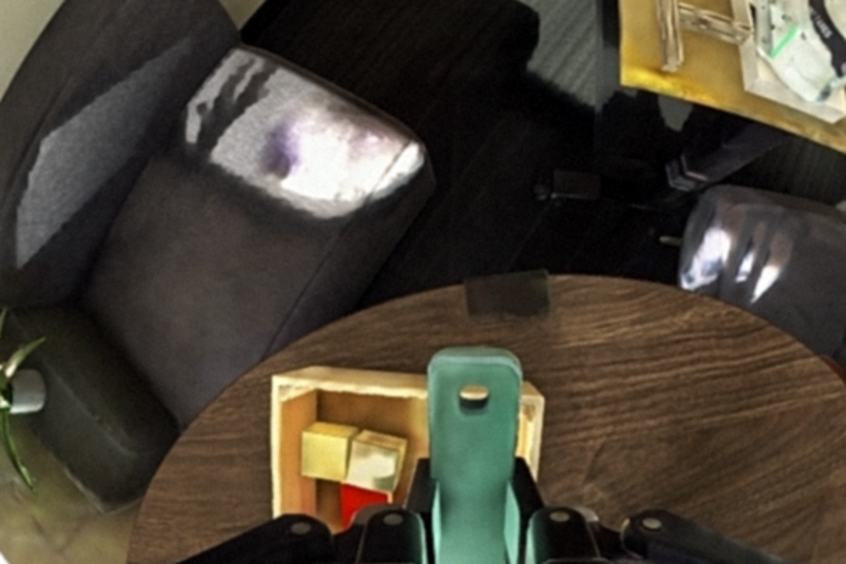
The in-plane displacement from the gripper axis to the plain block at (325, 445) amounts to 3.0in to the left and 1.1in down.
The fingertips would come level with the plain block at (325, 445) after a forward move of 4.3in.
